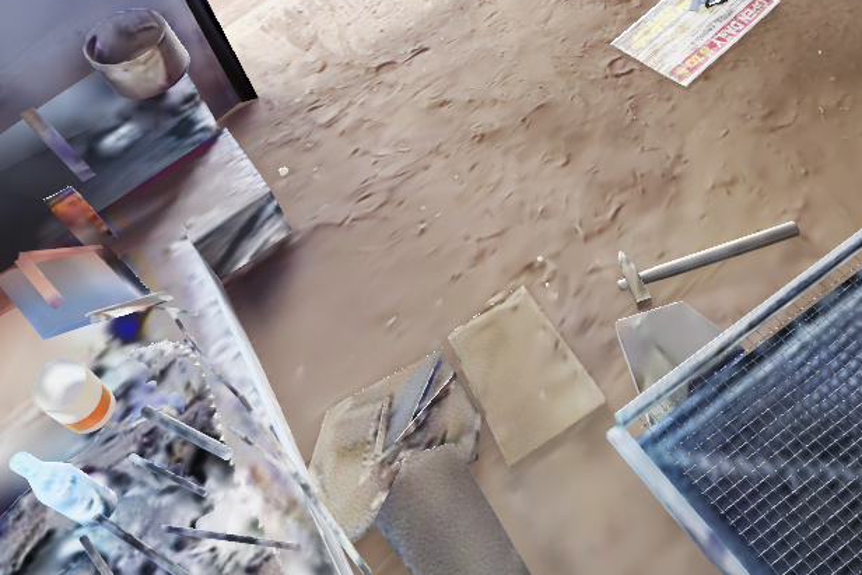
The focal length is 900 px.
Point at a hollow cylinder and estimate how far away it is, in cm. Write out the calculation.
Position in the image: (147, 59)
Endpoints: (109, 15), (162, 92)
Span in pixels = √((162 − 109)² + (92 − 15)²) = 93 px
Actual span ≈ 25.8 cm
Distance from the camera = focal length × actual span ÷ span in pixels = 900 × 25.8 ÷ 93 = 249.7 cm
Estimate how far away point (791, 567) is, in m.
1.82
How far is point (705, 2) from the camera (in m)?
2.80
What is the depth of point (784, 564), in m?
1.83
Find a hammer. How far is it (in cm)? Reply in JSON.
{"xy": [636, 290], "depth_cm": 230.2}
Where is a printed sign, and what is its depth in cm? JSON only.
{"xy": [673, 52], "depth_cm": 275.9}
